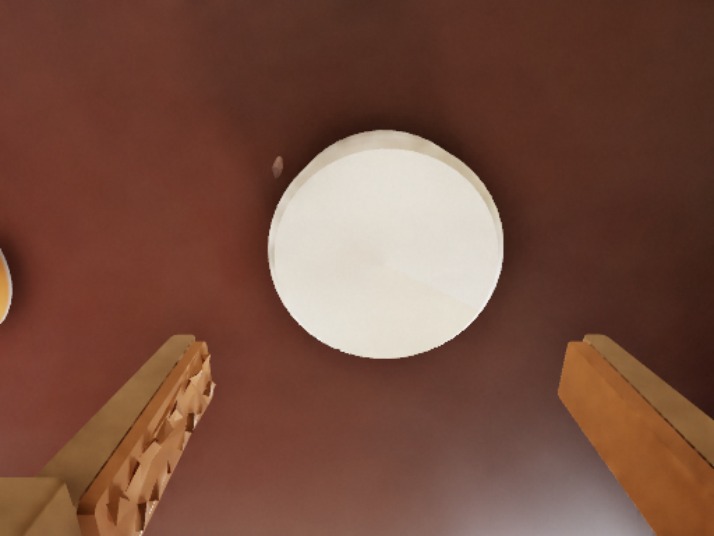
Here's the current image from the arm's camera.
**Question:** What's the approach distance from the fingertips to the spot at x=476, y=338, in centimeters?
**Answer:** 4.0 cm

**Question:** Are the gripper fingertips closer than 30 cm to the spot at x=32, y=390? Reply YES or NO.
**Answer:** YES

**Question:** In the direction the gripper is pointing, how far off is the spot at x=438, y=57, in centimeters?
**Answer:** 3.9 cm

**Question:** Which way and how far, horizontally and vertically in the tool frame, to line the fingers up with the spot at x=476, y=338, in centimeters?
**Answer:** 2.9 cm right, 1.7 cm down

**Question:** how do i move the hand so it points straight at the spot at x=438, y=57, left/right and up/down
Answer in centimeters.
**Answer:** 1.3 cm right, 5.7 cm up

